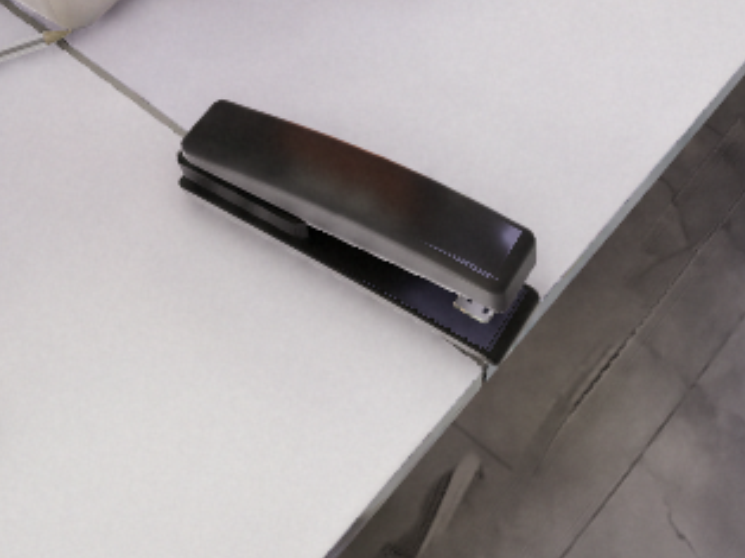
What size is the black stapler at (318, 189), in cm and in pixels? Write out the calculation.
Real span ≈ 15.3 cm
Edge pixels: (197, 122), (535, 310)
Span in pixels = sqrt((535 - 197)^2 + (310 - 122)^2) = 387 px
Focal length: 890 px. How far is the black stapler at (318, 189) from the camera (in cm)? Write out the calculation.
Depth = focal length * real span / span in pixels = 890 * 15.3 / 387 = 35.2 cm
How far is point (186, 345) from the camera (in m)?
0.355
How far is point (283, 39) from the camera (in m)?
0.394
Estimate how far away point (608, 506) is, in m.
1.174
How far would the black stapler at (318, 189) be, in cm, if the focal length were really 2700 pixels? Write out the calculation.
Depth = focal length * real span / span in pixels = 2700 * 15.3 / 387 = 106.7 cm
